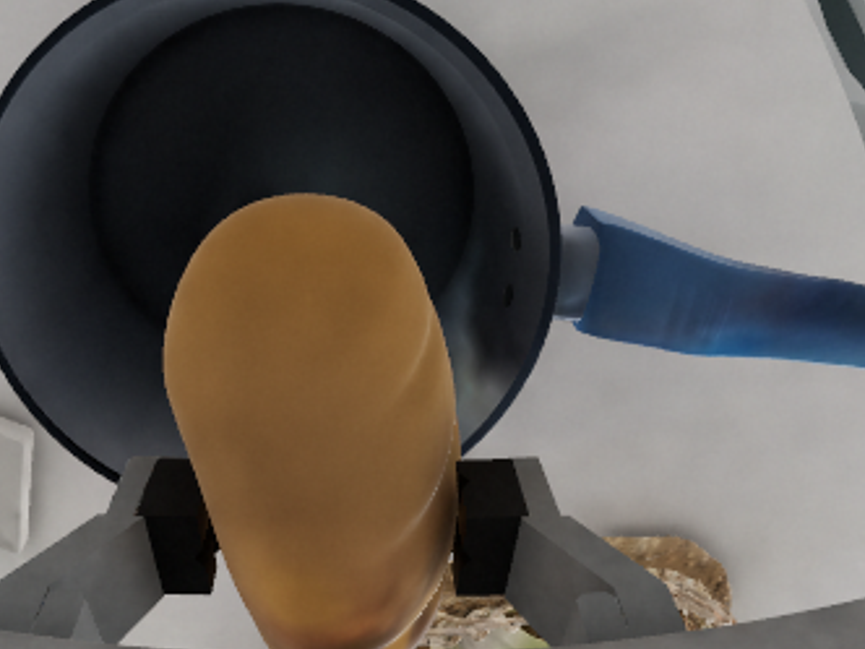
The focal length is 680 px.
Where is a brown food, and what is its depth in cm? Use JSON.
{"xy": [306, 535], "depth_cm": 8.3}
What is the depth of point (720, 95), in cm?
23.2
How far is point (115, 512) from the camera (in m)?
0.096
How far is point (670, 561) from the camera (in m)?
0.339
